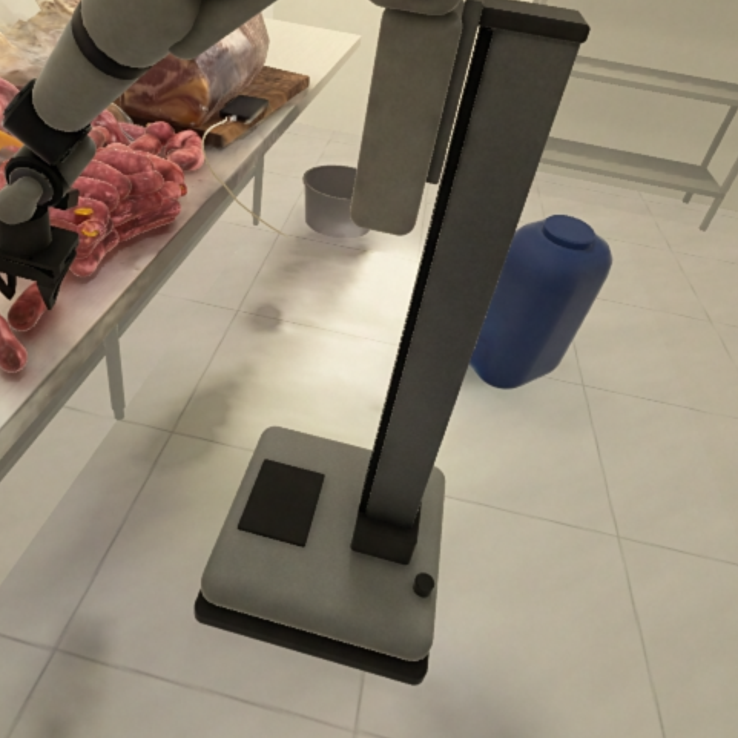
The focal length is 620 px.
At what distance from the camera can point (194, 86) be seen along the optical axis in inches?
45.76

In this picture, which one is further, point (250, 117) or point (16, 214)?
point (250, 117)

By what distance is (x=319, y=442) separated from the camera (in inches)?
60.40

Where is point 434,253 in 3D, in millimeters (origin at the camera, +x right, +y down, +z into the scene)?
(95, -167, 892)

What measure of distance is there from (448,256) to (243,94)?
83.5 centimetres

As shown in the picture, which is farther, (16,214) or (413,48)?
(413,48)

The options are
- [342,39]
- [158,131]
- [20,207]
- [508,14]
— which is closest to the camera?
[20,207]

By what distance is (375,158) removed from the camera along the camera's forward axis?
778 mm

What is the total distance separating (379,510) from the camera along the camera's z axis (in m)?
1.27

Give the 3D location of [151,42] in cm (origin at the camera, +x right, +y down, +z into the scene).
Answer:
(-14.8, -22.2, 39.5)

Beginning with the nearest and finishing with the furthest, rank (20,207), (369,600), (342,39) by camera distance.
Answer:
1. (20,207)
2. (369,600)
3. (342,39)

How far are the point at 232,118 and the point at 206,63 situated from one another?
0.13m

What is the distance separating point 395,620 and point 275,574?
24.8cm

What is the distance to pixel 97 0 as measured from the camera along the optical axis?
38.0 centimetres

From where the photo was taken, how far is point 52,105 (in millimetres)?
485

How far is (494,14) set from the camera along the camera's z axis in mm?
685

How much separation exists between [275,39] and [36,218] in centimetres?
167.1

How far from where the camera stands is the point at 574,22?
2.245ft

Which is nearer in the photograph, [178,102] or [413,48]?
[413,48]

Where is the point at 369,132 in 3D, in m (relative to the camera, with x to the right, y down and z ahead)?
(0.000, -0.298, 0.762)

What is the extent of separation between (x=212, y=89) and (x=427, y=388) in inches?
28.72

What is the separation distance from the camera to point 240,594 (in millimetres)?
1219

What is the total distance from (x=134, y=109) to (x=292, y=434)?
2.720 feet
